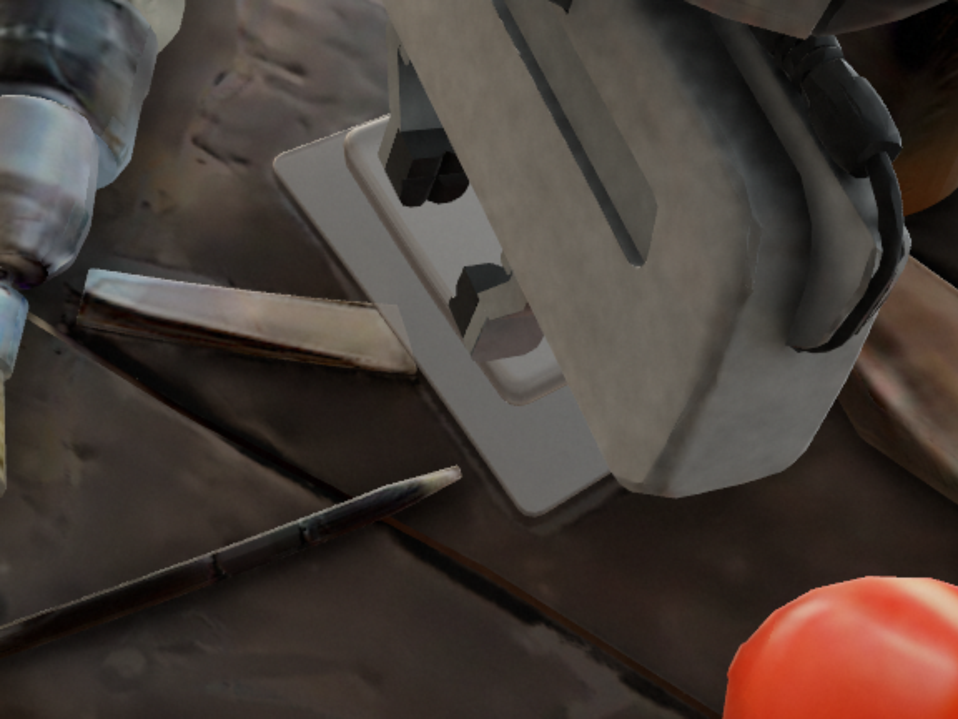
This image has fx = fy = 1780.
**What's the overall length of the short metal strip at (217, 317)? Tell me briefly.**
Maybe 94 mm.

